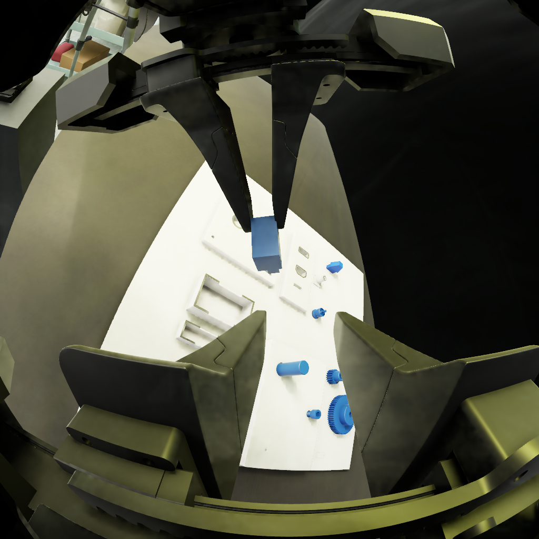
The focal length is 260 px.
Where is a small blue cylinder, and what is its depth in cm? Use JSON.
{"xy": [290, 369], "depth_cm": 27.3}
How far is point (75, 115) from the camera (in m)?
0.08
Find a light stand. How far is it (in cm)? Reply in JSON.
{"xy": [129, 37], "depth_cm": 39.1}
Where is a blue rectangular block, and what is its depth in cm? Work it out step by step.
Location: (265, 261)
Edge pixels: (251, 246), (280, 243)
Size in the image = sqrt((280 - 251)^2 + (246 - 243)^2) = 29 px
Real size ≈ 1.3 cm
Distance from the camera = focal length * real size / size in the image = 260 * 1.3 / 29 = 11.7 cm
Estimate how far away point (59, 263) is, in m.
0.19
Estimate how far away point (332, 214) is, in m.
0.55
